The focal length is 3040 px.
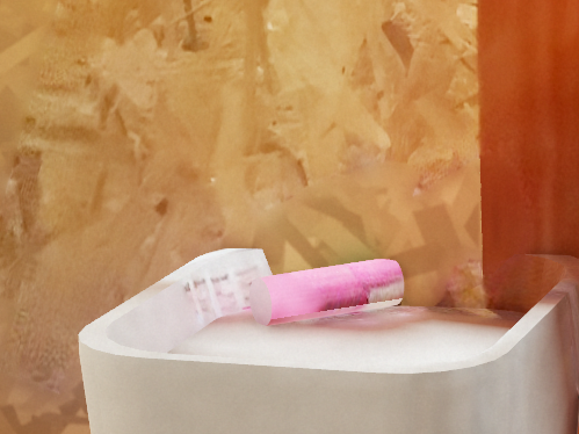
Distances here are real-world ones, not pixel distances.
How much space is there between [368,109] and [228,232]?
12.9 cm

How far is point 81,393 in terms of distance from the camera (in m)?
2.072

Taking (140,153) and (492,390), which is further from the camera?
(140,153)

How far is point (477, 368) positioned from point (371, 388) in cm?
6.1

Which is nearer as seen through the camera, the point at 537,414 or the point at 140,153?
the point at 537,414

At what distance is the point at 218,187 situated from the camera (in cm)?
201.8

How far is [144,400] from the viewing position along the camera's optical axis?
1.752m

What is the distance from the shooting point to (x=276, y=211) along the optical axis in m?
2.013

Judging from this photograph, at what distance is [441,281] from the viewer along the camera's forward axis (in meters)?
1.999

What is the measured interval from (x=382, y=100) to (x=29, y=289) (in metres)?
0.281

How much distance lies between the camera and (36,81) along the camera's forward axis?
203.0 centimetres

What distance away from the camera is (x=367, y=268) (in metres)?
1.990

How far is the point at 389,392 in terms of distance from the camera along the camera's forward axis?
1.702 meters

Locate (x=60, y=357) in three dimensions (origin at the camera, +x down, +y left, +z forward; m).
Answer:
(0.096, 0.156, 2.070)

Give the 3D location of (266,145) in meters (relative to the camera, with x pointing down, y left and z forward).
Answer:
(-0.047, 0.015, 2.005)

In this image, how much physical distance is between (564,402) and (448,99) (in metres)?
0.217
